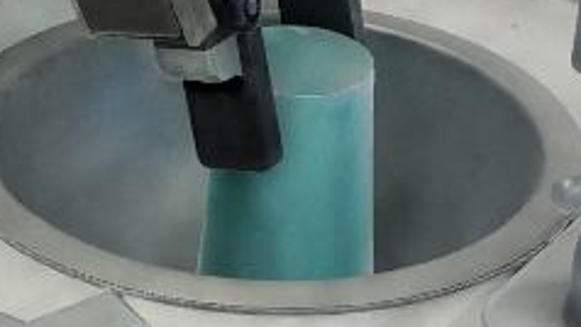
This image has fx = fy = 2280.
> which is nearer, point column 465, row 132 or point column 460, row 284
point column 460, row 284
> What's the z-distance of point column 552, row 113 from the camera? Round it. Don't use digits.
sixty centimetres
> Find the distance between point column 162, row 69 and the camera. Round it. Don't use digits.
fifty-five centimetres
